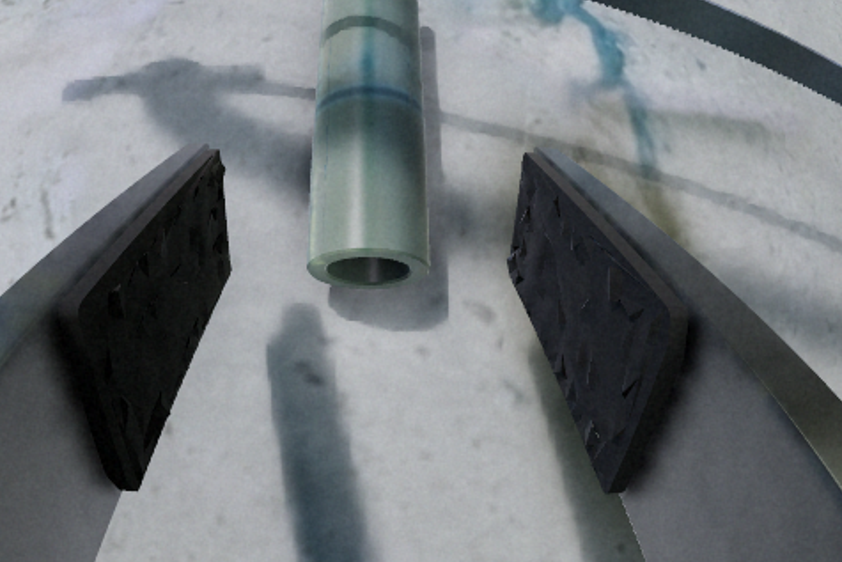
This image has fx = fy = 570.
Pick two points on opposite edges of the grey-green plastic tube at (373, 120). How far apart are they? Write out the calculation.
Real size ≈ 2.3 cm
Edges: (314, 120), (424, 120)
Size in the image = 424 - 314 = 110 px
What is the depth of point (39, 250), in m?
0.125
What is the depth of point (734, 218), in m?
0.129
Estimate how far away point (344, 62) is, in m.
0.110
